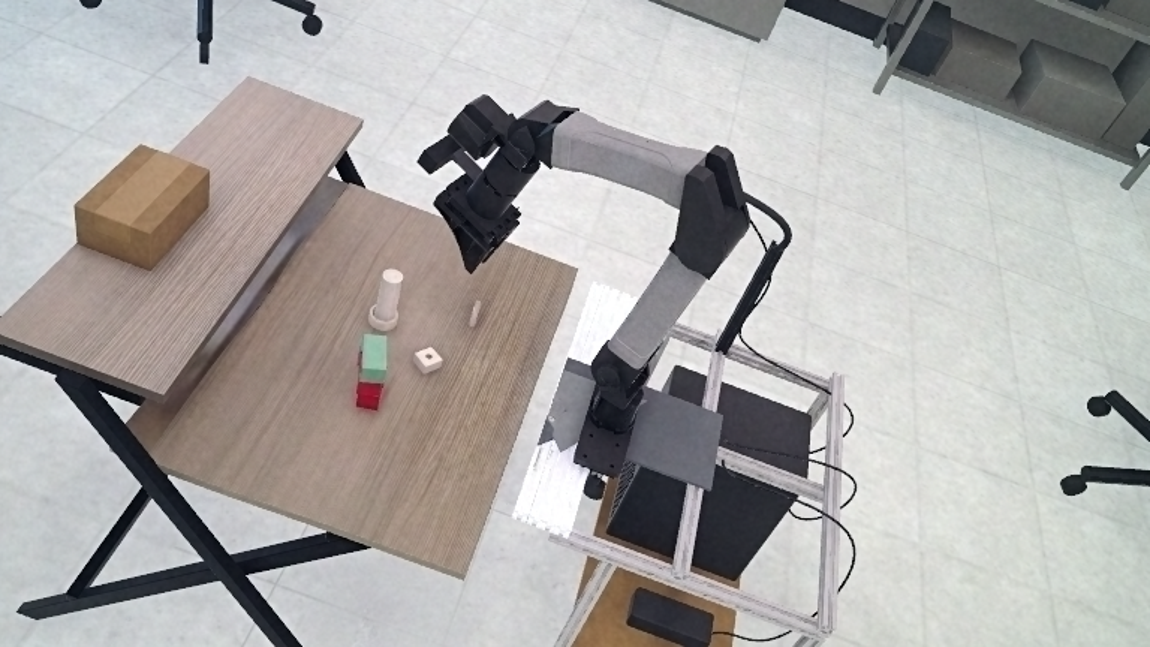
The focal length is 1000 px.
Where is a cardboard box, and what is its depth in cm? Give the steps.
Location: (132, 219)
Opposite edges: (99, 252), (184, 159)
Span in pixels = sqrt((184 - 99)**2 + (252 - 159)**2) = 126 px
Actual span ~ 16.3 cm
Depth = focal length * actual span / span in pixels = 1000 * 16.3 / 126 = 129.4 cm
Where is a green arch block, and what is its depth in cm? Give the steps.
Location: (373, 357)
Opposite edges: (372, 334), (372, 383)
Span in pixels = 383 - 334 = 49 px
Actual span ~ 6.7 cm
Depth = focal length * actual span / span in pixels = 1000 * 6.7 / 49 = 136.7 cm
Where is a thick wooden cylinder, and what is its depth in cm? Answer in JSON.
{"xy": [394, 283], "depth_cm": 140.3}
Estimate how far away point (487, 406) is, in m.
1.414
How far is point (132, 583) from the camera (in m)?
1.432
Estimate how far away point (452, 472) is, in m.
1.318
